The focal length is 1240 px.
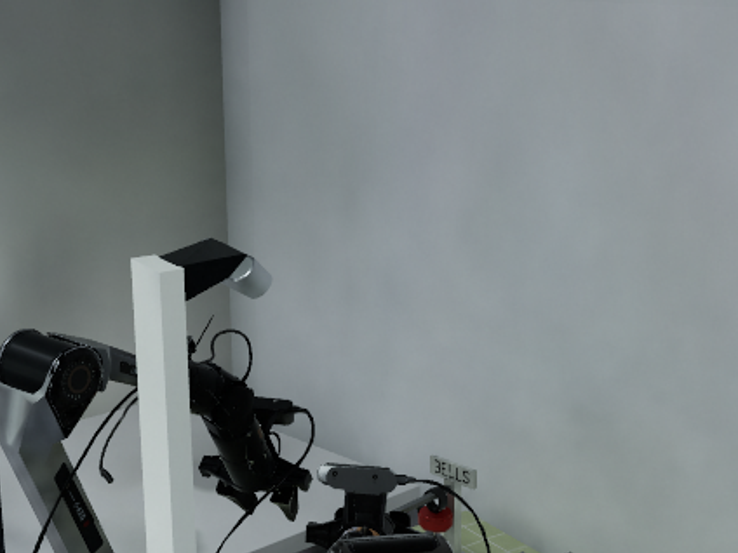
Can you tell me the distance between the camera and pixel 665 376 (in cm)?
148.9

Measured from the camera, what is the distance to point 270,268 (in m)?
2.233

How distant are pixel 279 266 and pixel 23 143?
494mm

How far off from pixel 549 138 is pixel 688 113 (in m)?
0.228

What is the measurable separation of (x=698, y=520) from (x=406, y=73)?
748 millimetres

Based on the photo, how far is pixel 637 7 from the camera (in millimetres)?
1431

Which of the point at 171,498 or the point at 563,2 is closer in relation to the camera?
the point at 171,498

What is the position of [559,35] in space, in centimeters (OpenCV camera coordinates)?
(23.7, -30.0, 154.1)

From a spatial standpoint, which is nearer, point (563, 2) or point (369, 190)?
point (563, 2)

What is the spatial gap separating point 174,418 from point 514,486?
0.901 m

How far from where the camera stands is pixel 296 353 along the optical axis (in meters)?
2.203

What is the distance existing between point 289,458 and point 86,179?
2.000 feet

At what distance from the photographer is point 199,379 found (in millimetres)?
1345

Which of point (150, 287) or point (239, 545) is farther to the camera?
point (239, 545)

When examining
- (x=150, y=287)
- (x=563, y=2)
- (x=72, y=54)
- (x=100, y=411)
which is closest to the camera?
(x=150, y=287)

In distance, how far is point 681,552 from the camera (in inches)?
59.66

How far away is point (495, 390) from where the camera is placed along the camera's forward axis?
1.758 meters

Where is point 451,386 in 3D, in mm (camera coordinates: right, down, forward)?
(122, 163, 1841)

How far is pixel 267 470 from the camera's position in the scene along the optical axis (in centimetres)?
148.6

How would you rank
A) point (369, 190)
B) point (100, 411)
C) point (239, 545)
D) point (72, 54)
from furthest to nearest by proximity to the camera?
point (100, 411)
point (72, 54)
point (369, 190)
point (239, 545)

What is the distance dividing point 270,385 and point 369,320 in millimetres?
382

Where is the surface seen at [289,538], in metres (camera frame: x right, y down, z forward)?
(-0.114, 0.375, 1.779)

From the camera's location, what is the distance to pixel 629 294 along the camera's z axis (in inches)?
59.70
